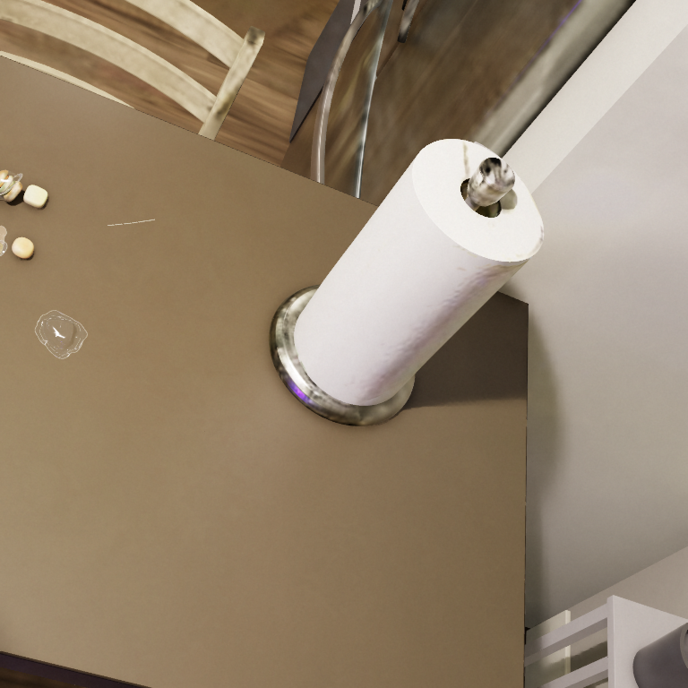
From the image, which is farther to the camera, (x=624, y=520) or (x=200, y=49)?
(x=200, y=49)

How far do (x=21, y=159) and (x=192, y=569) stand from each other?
0.48m

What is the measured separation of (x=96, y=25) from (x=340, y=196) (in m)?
0.41

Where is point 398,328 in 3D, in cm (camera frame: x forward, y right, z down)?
(105.1, 5.3, -1.5)

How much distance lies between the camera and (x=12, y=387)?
103.4cm

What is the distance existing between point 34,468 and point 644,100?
70.2 centimetres

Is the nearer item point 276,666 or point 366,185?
point 276,666

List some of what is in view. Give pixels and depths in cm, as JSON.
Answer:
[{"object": "small clear plastic wrapper", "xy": [53, 335], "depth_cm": 106.6}, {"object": "metal paper towel holder", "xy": [277, 343], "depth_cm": 117.4}, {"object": "white paper towel roll", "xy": [365, 356], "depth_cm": 109.6}, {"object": "wooden chair", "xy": [240, 64], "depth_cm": 138.3}]

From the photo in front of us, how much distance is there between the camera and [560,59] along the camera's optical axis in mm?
1237

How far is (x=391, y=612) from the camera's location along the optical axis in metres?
1.08

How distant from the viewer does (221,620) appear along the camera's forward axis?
1006 mm

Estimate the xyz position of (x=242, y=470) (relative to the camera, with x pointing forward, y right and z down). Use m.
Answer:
(1.094, -0.103, 0.128)

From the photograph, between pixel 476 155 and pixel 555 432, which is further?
pixel 555 432

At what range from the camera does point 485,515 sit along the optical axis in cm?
119.5

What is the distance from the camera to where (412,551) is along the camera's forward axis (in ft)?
3.71

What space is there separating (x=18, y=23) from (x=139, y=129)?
306 mm

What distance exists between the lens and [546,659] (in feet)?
7.00

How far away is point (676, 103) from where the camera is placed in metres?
1.10
